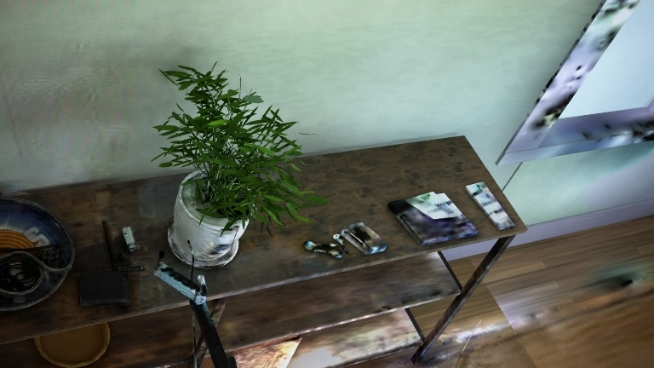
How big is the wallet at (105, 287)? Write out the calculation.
Real size ≈ 10.5 cm
Edge pixels: (78, 288), (129, 287)
Apparent size = √((129 − 78)² + (288 − 287)²) = 51 px
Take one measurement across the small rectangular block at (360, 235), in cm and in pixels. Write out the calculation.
Real size ≈ 10.3 cm
Edge pixels: (347, 225), (380, 251)
Apparent size = √((380 − 347)² + (251 − 225)²) = 42 px
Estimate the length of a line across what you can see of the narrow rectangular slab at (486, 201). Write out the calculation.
Real size ≈ 16.2 cm
Edge pixels: (473, 184), (508, 228)
Apparent size = √((508 − 473)² + (228 − 184)²) = 56 px
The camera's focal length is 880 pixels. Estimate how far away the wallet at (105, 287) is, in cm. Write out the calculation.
Depth = focal length × real size ÷ apparent size = 880 × 10.5 ÷ 51 = 181.2 cm
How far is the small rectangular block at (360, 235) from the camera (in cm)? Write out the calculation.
Depth = focal length × real size ÷ apparent size = 880 × 10.3 ÷ 42 = 215.8 cm
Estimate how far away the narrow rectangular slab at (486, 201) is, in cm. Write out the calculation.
Depth = focal length × real size ÷ apparent size = 880 × 16.2 ÷ 56 = 254.6 cm
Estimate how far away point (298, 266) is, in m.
2.09
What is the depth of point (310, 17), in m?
1.95
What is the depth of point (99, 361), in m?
2.14
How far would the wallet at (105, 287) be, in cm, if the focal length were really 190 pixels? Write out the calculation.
Depth = focal length × real size ÷ apparent size = 190 × 10.5 ÷ 51 = 39.1 cm
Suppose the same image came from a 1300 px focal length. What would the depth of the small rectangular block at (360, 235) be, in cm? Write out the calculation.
Depth = focal length × real size ÷ apparent size = 1300 × 10.3 ÷ 42 = 318.8 cm
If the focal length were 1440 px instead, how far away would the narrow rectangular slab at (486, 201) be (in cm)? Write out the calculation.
Depth = focal length × real size ÷ apparent size = 1440 × 16.2 ÷ 56 = 416.6 cm
